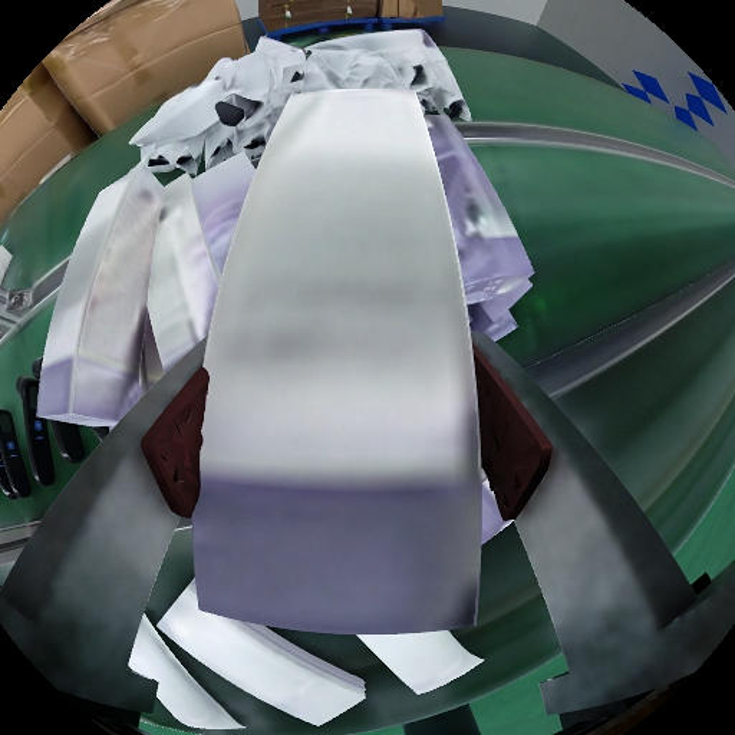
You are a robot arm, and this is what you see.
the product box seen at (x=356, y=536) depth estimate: 0.043 metres
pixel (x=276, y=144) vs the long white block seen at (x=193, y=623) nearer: pixel (x=276, y=144)
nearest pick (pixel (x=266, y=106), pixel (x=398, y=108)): pixel (x=398, y=108)
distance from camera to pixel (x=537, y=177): 0.347 metres
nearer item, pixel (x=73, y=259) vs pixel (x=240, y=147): pixel (x=73, y=259)
